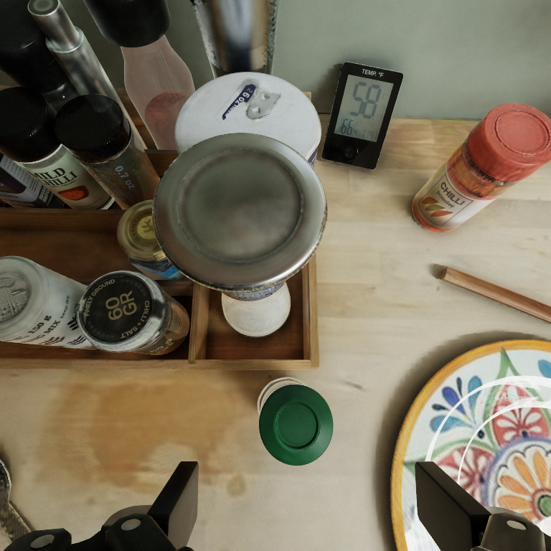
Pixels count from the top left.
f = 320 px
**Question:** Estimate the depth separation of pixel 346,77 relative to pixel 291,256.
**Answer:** About 197 millimeters

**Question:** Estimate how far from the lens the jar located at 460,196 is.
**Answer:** About 271 millimeters

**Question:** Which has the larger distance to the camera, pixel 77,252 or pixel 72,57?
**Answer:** Pixel 77,252

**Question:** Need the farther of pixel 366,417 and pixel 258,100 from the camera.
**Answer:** Pixel 366,417

